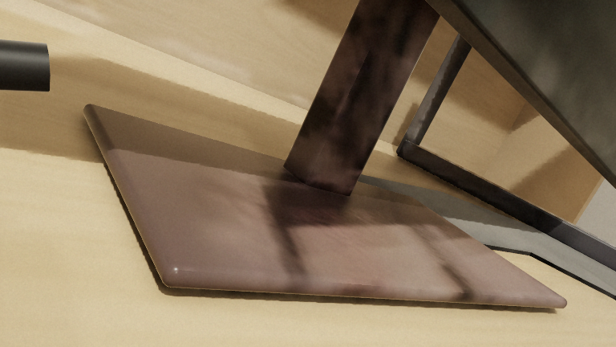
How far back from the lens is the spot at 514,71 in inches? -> Somewhere near 10.9 inches.
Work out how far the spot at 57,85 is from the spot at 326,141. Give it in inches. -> roughly 5.9 inches
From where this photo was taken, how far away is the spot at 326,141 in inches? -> Looks like 10.0 inches.
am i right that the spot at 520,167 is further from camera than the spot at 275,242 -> Yes.
